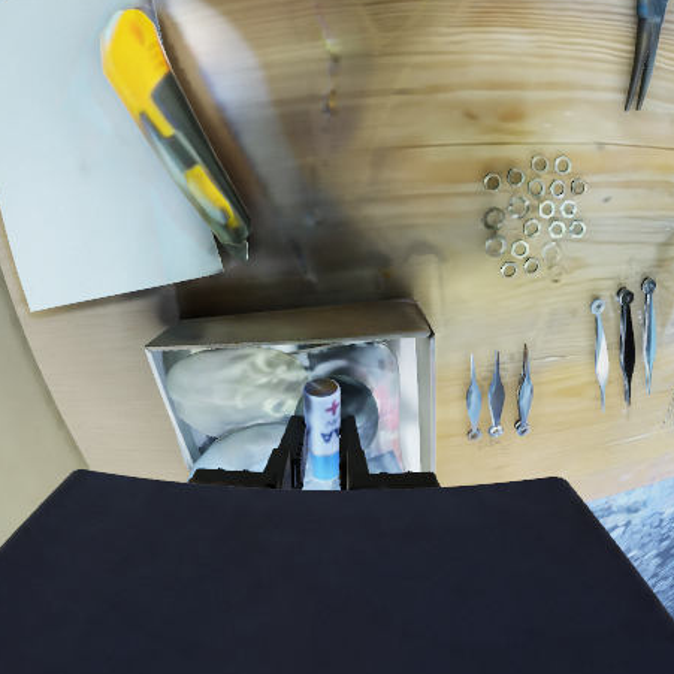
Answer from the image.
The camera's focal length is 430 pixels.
Point (139,5) or point (467,490), farther from camera?
I'd go with point (139,5).

Can you tell me which is farther away, point (189,498) or the yellow handled pliers at (649,14)?
The yellow handled pliers at (649,14) is further.

If I'm looking through this camera, how far away is point (62,567) (cm)?
Looks like 6.9 cm.

Distance from camera to point (27,142): does it exceed 9.8 cm? (Y/N)
Y

Quick check: how far is point (525,354) from the yellow handled pliers at (649,14) (cm)?
22.9 cm or so.

quick q: point (82,175) farther from cam than point (525,354)? (Y/N)
N

Point (139,5) from point (27,142), distance (cm)?
Around 10.7 cm.

